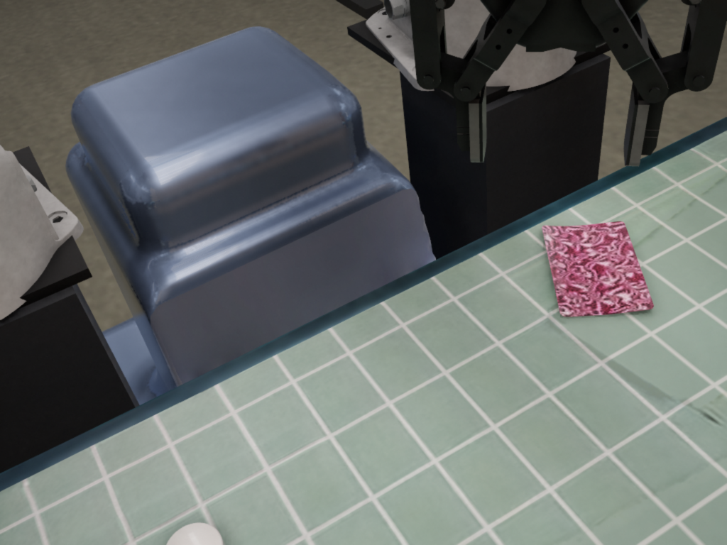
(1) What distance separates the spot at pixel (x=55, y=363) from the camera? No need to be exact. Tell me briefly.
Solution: I'd say 57 cm.
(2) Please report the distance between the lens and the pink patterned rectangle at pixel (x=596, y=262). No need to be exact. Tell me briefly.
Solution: 50 cm, roughly.
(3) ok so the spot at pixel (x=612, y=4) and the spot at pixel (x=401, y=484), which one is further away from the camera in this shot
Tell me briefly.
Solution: The spot at pixel (x=401, y=484) sits farther back.
